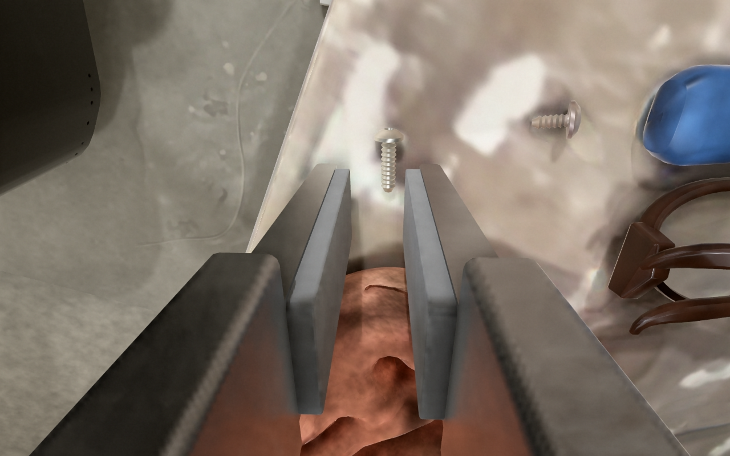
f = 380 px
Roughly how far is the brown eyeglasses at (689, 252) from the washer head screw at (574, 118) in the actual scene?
0.041 m
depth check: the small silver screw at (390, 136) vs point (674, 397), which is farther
point (674, 397)
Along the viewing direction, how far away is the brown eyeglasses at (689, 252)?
0.087 m
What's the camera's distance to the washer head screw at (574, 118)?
0.085 m
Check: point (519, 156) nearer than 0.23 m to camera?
yes
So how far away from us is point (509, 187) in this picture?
0.100 m
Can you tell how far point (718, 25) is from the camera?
0.089 m
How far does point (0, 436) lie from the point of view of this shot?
1.188 m
